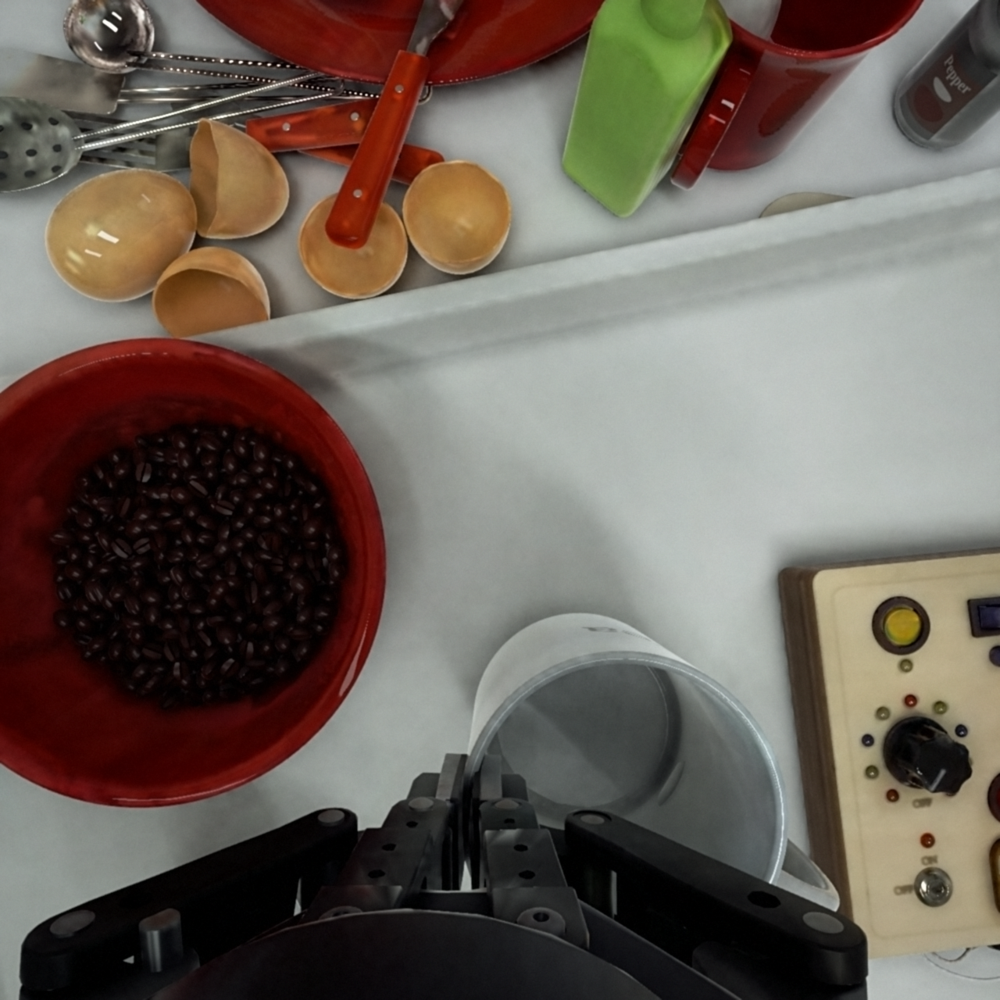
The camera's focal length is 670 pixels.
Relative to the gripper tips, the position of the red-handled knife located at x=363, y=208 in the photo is higher.
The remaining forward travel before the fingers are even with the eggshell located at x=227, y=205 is 6.7 cm.
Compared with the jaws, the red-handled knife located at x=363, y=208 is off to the left.
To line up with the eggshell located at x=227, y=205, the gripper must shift left.
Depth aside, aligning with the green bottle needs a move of 6.0 cm to the right and 22.2 cm up.
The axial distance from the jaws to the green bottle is 4.1 cm.
